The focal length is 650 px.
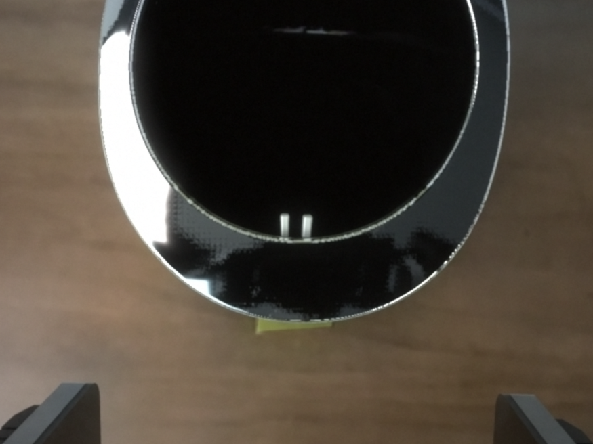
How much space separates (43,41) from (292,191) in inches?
6.21

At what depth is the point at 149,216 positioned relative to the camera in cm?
19.5

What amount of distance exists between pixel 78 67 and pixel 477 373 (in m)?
0.261

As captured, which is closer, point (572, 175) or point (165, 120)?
point (165, 120)

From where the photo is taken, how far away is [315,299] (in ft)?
0.649

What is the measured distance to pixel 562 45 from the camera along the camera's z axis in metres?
0.347

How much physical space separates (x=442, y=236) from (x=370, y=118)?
6.06 inches

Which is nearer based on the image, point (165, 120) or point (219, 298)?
point (219, 298)

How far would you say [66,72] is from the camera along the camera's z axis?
0.349 metres

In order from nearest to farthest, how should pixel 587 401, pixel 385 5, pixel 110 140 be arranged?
pixel 110 140 → pixel 385 5 → pixel 587 401

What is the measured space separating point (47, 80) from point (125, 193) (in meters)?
0.187

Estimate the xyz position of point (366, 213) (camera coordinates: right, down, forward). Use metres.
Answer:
(0.035, -0.004, 0.333)

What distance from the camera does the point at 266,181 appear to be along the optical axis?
33.6 cm

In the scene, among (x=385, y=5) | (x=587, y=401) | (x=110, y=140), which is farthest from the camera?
(x=587, y=401)

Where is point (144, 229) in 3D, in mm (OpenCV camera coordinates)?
(-46, 2, 195)

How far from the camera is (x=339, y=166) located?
336mm

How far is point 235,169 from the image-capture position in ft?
1.104

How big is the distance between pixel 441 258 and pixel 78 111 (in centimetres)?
22.9

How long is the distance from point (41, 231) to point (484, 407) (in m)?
0.242

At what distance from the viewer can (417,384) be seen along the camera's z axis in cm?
32.7

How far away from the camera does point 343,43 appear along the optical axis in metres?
0.304

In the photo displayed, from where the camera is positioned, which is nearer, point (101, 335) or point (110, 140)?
point (110, 140)

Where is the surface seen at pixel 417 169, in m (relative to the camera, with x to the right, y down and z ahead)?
(0.062, -0.027, 0.335)
